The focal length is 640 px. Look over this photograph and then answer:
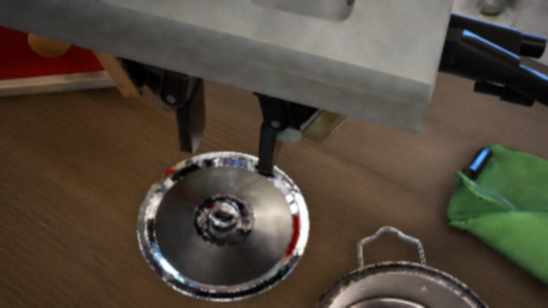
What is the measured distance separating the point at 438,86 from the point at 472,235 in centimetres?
11.8

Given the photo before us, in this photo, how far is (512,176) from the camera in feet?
1.294

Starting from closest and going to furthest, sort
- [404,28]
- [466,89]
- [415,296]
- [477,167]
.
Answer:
[404,28] → [415,296] → [477,167] → [466,89]

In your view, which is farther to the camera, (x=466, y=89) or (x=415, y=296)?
(x=466, y=89)

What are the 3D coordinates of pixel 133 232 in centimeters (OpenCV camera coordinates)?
(-8.0, 4.5, 36.3)

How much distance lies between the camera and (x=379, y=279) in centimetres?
32.8

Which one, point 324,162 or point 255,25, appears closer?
point 255,25

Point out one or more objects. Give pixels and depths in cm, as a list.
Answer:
- metal pot lid (196, 225): 36.3 cm

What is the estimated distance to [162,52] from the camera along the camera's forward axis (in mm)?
141

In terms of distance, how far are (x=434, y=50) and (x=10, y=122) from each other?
342mm

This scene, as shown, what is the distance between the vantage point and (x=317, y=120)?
0.889 ft

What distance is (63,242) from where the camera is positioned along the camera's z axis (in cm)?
35.7

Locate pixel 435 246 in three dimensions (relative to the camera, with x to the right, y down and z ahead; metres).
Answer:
(0.093, 0.054, 0.368)

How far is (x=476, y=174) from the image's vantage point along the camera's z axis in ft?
1.199

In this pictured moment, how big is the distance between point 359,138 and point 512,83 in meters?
0.281

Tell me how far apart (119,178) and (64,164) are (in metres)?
0.035

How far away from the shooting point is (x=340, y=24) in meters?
0.129

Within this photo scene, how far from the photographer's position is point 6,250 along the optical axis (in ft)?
1.156
